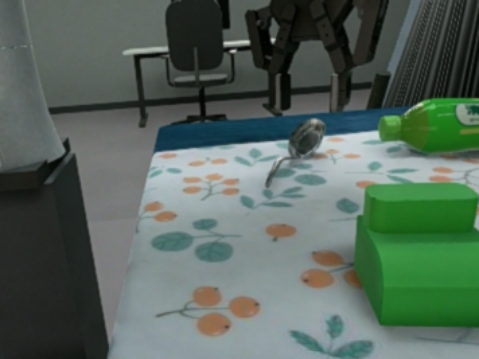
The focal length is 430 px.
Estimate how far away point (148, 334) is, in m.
0.237
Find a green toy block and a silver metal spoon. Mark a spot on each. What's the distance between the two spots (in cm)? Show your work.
Green toy block: at (407, 283), depth: about 22.2 cm
Silver metal spoon: at (316, 128), depth: about 54.4 cm
Offset in the image plane: about 13.7 cm
Depth offset = 54.4 - 22.2 = 32.2 cm
Straight-line distance = sqrt(offset in the image plane^2 + depth offset^2) = sqrt(13.7^2 + 32.2^2) = 35.0 cm
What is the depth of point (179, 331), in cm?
23.8
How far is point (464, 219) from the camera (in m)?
0.240
